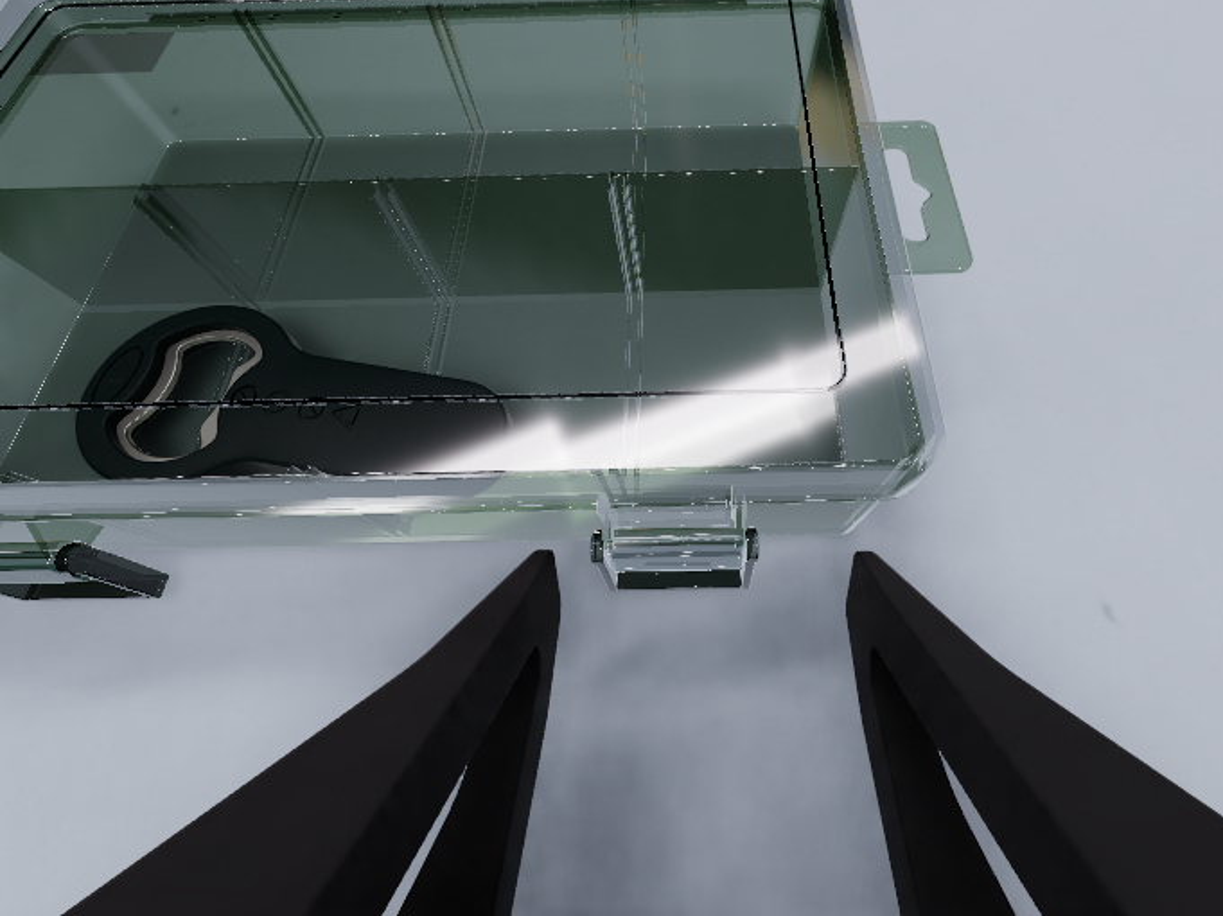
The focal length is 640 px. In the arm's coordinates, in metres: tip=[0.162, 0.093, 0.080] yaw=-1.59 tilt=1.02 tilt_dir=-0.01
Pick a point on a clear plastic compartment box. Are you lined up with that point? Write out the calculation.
Clear plastic compartment box: at (448, 198)
Spot straight below the gripper: (703, 602)
Error right in the picture ≈ -0.046 m
Error up in the picture ≈ 0.062 m
Picture right, in the arm's axes = (cos(yaw), sin(yaw)) = (cos(-1.59), sin(-1.59)) = (-0.019, -1.000)
Picture up, in the arm's axes = (-sin(yaw), cos(yaw)) = (1.000, -0.019)
Move = error right × picture right + error up × picture up = -0.046 × (-0.019, -1.000) + 0.062 × (1.000, -0.019) = (0.063, 0.045) m
New position = tip + move = (0.162, 0.093) + (0.063, 0.045) = (0.225, 0.138) m
Length of the move = √(0.063² + 0.045²) = 0.077 m
Lined up (within 0.02 m)? 0.077 ≥ 0.02, so no
